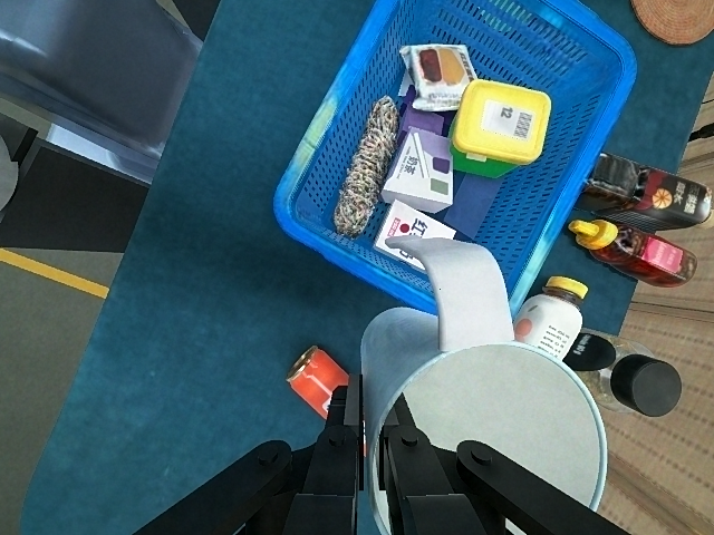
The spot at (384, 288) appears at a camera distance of 21.5 cm.
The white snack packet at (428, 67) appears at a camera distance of 25.7 cm.
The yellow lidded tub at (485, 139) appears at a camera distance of 21.7 cm.
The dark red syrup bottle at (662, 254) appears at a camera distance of 29.2 cm.
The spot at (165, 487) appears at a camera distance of 29.1 cm.
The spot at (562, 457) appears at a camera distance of 8.3 cm.
